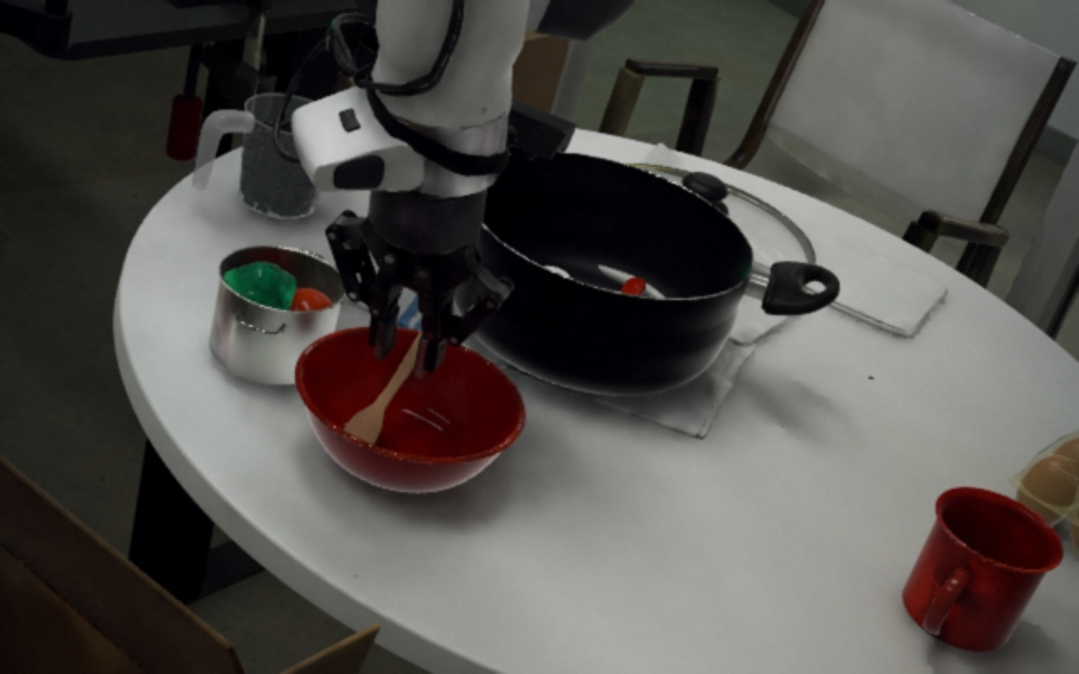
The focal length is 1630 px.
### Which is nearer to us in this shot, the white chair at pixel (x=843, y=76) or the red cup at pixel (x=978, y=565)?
red cup

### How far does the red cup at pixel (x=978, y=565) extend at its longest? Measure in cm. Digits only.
11

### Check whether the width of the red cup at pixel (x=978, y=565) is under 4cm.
No.

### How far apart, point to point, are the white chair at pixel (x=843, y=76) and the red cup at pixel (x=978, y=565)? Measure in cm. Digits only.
161

